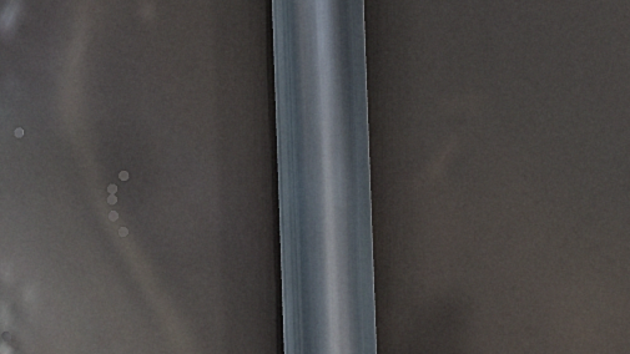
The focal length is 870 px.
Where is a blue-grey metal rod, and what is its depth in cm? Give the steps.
Pixel: (328, 227)
Endpoints: (280, 255), (372, 252)
Span in pixels = √((372 − 280)² + (255 − 252)²) = 92 px
Real span ≈ 1.5 cm
Depth = focal length × real span / span in pixels = 870 × 1.5 / 92 = 14.2 cm
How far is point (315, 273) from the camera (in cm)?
13.4
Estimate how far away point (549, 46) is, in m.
0.143
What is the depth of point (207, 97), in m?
0.153
